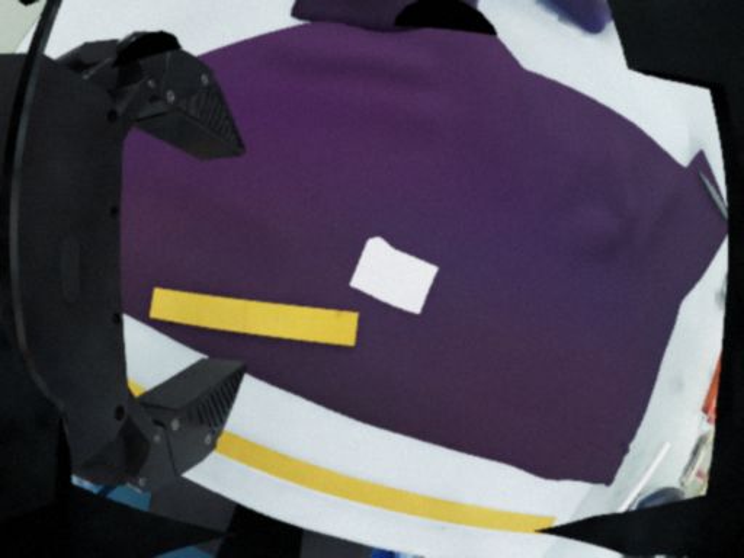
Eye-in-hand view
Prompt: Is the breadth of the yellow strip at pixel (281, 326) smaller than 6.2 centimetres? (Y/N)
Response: Y

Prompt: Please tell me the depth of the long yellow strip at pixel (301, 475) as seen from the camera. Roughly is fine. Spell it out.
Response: twenty-six centimetres

